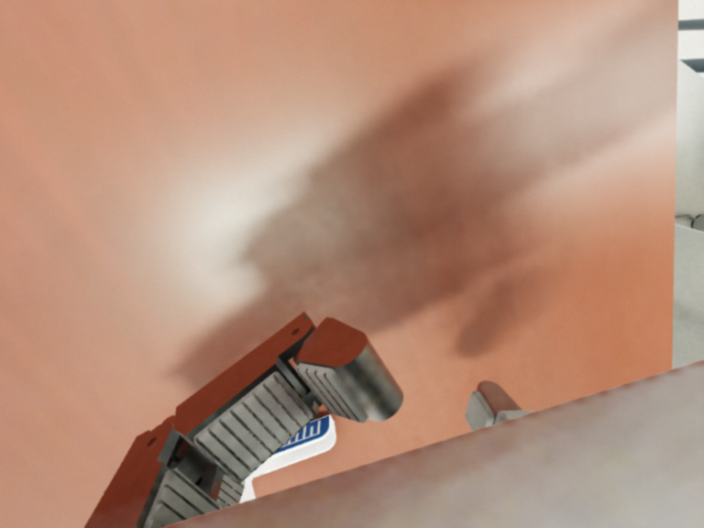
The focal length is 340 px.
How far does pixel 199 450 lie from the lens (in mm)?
100

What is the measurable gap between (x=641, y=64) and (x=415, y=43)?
111 millimetres

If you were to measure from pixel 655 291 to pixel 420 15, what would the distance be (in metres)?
0.21

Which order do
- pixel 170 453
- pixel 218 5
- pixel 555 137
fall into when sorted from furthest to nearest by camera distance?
pixel 555 137 → pixel 218 5 → pixel 170 453

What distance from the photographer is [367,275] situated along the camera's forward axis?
0.623 ft

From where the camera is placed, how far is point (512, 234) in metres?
0.19

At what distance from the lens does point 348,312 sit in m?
0.20

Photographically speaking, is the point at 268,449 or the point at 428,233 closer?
the point at 268,449

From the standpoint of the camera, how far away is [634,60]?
161 millimetres

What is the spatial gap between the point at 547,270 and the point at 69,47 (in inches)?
10.05

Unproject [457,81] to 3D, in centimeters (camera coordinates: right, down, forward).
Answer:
(4.9, -8.4, 15.7)

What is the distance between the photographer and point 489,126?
16.6 centimetres

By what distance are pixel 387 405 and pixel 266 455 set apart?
0.04m

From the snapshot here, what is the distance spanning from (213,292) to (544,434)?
6.89 inches

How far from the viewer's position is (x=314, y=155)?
0.534 feet

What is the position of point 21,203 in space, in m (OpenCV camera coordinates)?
(-0.153, -0.028, 0.158)

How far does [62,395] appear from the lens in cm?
20.0

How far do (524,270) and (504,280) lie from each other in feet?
0.04

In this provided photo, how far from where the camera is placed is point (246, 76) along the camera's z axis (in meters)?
0.15

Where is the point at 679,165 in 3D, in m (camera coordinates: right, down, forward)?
(0.509, -0.153, 0.528)

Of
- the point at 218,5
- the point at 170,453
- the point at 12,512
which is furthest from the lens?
the point at 12,512

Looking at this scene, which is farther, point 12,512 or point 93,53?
point 12,512
